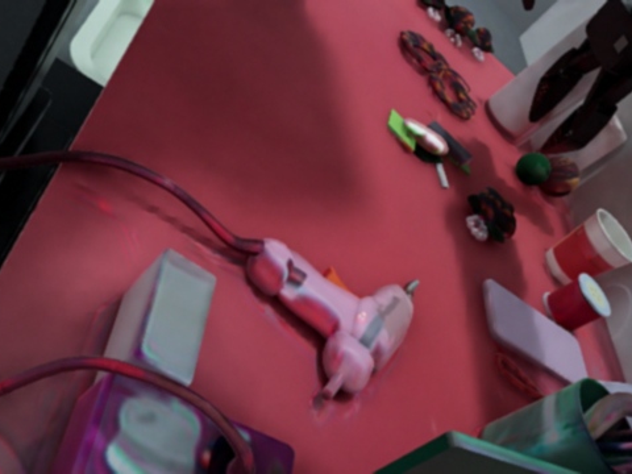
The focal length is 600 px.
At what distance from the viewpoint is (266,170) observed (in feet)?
1.474

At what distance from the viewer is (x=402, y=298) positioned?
0.434 metres

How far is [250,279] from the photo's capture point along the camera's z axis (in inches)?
14.90

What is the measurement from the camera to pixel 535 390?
0.524 m

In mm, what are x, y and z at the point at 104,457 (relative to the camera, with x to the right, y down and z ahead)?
(-79, 83, 228)

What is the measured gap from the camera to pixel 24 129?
0.731 metres

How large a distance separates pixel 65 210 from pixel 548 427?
1.052ft

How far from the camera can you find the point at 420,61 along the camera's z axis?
75.9 centimetres

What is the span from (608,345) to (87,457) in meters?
0.644

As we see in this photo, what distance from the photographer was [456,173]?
67.6 centimetres

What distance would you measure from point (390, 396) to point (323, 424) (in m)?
0.068

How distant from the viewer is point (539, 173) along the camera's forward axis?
776 millimetres

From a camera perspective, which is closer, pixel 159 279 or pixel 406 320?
pixel 159 279

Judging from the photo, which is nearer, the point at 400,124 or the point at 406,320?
the point at 406,320

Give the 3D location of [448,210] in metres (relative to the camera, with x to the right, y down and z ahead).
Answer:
(0.136, -0.028, 0.613)

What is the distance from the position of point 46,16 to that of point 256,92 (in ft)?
0.695
